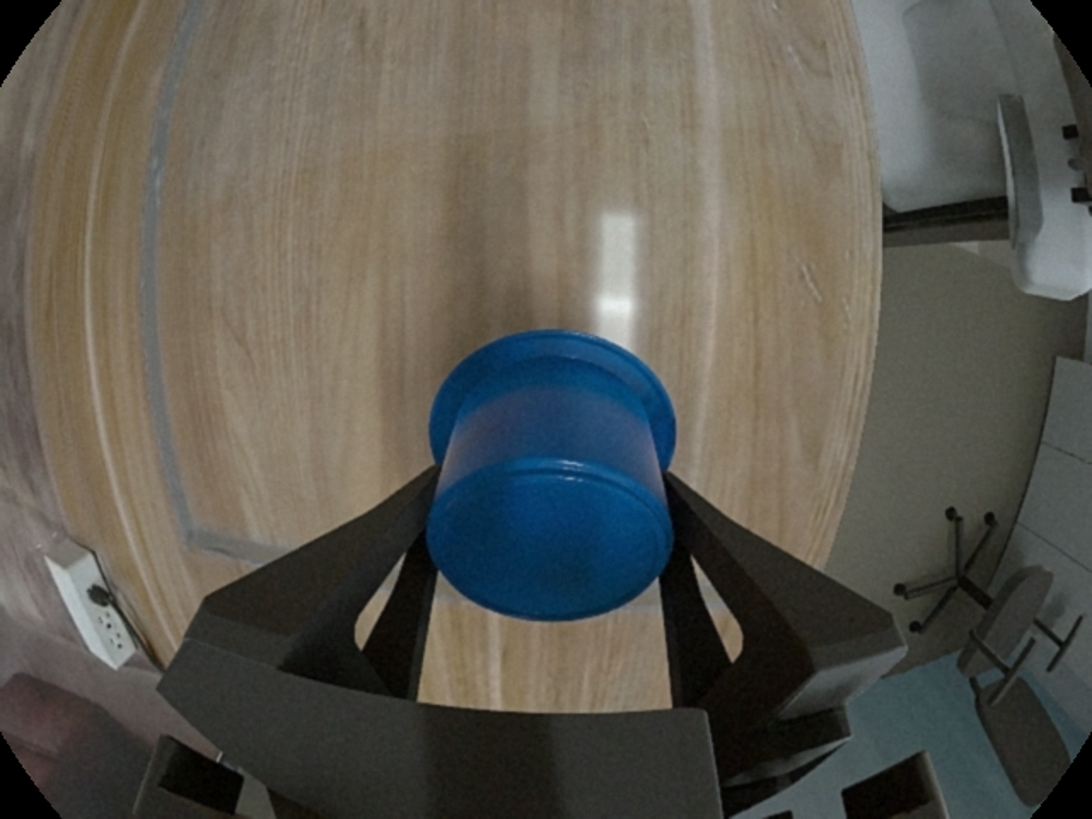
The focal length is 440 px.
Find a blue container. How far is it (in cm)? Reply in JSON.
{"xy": [543, 454], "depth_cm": 8.5}
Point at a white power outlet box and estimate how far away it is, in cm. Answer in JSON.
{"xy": [89, 580], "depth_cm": 24.9}
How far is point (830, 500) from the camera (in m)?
0.227
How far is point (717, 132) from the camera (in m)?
0.179
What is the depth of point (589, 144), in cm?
18.4
